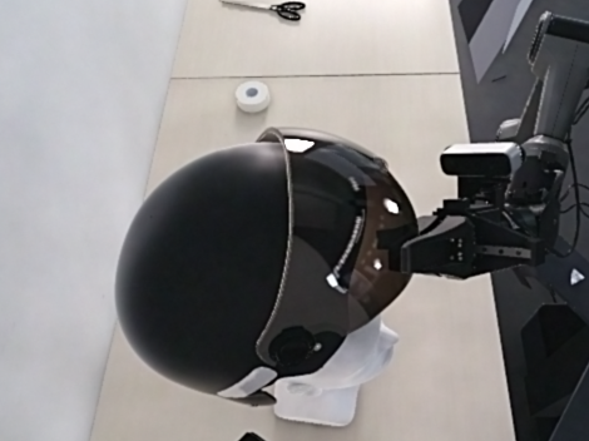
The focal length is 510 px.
- What's the actual width of the black helmet? Tell me briefly.
- roughly 9.6 inches
